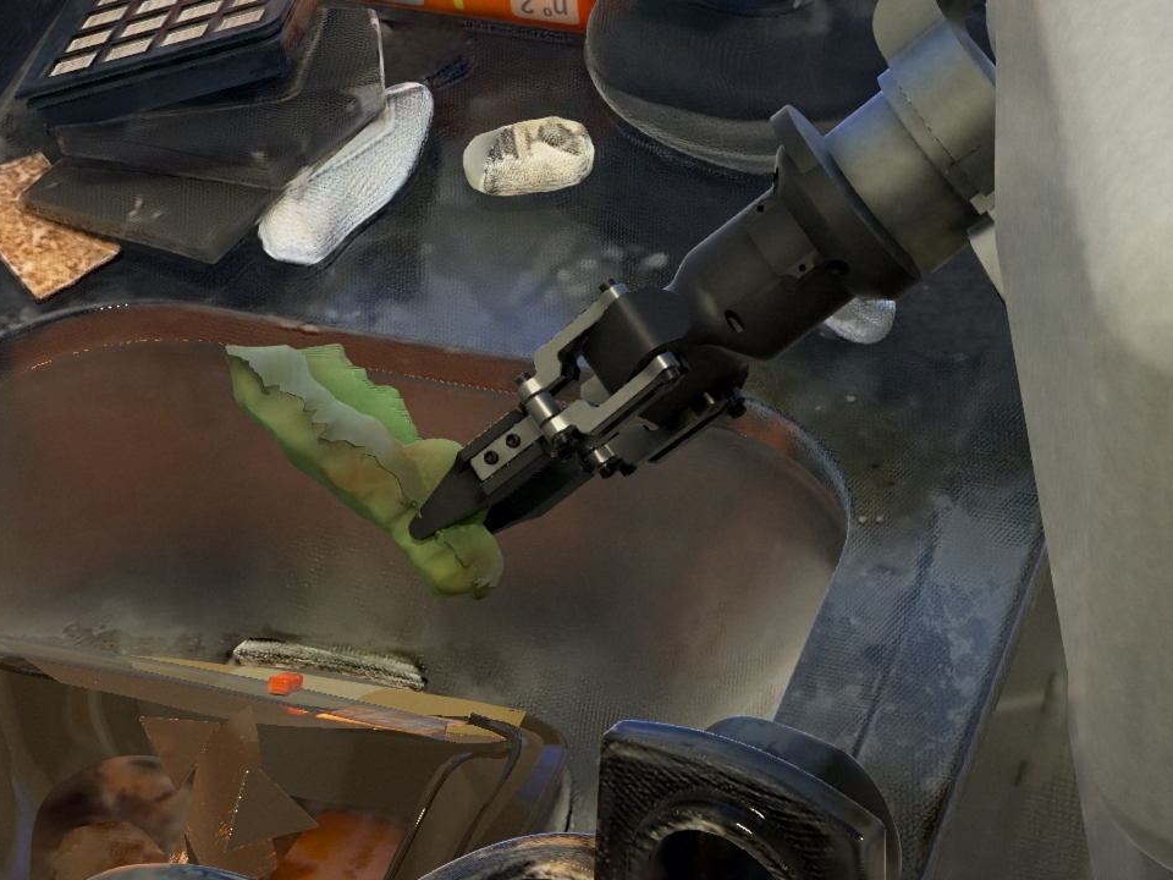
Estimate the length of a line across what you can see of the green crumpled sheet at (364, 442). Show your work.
Actual size: about 12.1 cm
Opposite edges: (264, 347), (502, 574)
Size in the image = sqrt((502 - 264)^2 + (574 - 347)^2) = 329 px
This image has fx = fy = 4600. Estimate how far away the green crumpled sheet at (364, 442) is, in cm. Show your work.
Distance from the camera = focal length * actual size / size in the image = 4600 * 12.1 / 329 = 169.2 cm
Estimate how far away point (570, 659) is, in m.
1.93
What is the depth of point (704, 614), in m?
1.88
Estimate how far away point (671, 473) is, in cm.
185.2
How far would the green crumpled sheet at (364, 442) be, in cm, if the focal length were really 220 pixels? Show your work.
Distance from the camera = focal length * actual size / size in the image = 220 * 12.1 / 329 = 8.1 cm
